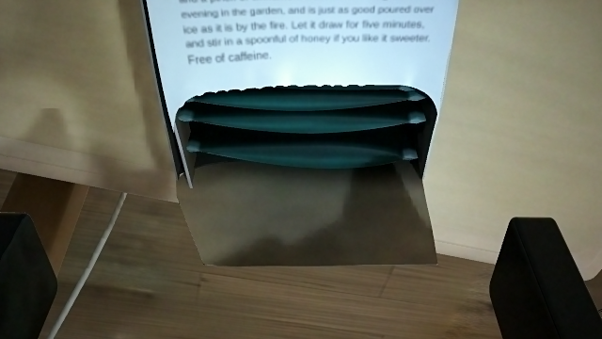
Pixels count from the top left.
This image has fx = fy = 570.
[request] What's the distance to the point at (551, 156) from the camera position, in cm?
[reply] 26.0
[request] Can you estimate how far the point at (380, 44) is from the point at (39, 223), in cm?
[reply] 25.0
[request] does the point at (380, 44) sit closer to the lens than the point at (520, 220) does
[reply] No.
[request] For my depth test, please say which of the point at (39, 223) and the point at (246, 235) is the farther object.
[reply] point at (39, 223)
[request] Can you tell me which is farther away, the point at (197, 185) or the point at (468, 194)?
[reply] point at (468, 194)
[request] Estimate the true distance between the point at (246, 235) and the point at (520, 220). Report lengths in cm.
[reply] 7.3
